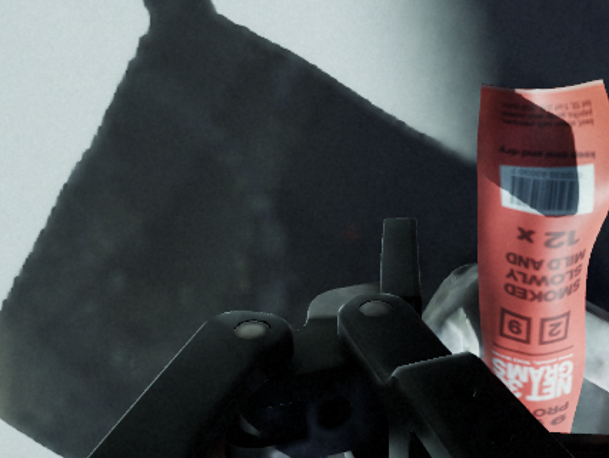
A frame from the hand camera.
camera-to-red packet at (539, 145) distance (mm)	172
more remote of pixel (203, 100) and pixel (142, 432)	pixel (203, 100)
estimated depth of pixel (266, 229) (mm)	304
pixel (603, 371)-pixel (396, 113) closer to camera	pixel (603, 371)
